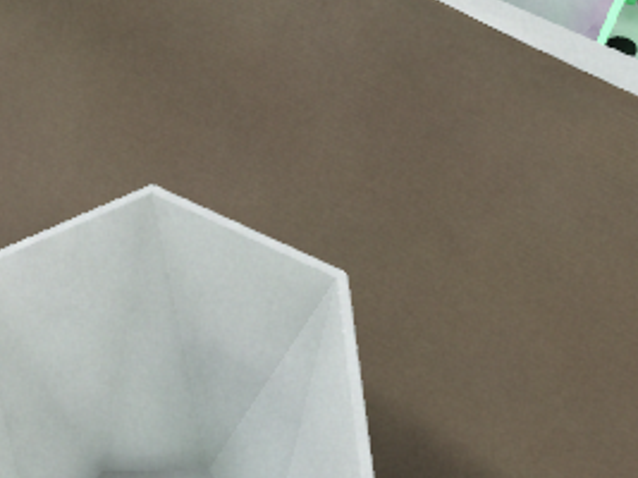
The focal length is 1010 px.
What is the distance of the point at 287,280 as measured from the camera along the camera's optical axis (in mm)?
208

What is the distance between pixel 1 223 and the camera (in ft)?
1.07

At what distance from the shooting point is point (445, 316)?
32.7 centimetres

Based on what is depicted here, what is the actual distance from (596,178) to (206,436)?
177 mm

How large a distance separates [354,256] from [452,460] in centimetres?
7.4

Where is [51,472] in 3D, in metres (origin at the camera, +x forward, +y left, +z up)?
(0.248, 0.067, -0.059)

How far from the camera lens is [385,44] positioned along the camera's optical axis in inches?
15.69

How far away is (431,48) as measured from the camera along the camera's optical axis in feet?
1.31

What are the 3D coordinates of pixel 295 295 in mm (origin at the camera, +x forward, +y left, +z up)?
(210, 5, -12)

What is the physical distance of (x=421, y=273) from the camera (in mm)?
336

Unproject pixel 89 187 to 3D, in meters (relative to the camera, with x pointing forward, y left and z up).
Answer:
(0.340, 0.079, 0.018)

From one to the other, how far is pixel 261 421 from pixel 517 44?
219 mm

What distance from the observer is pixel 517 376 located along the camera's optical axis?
1.040 feet

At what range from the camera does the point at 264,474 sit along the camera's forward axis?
253 mm

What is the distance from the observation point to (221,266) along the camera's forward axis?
0.703 feet
